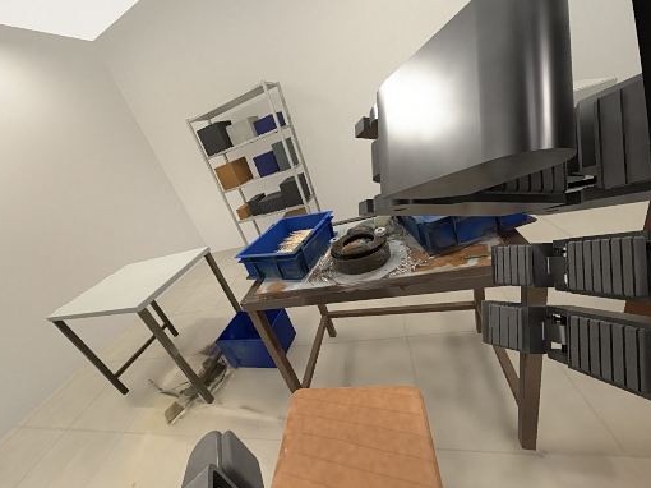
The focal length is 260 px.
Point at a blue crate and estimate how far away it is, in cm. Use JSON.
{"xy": [291, 265], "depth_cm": 95.6}
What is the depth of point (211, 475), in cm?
7.0
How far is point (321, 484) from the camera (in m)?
0.54
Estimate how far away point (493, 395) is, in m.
1.13
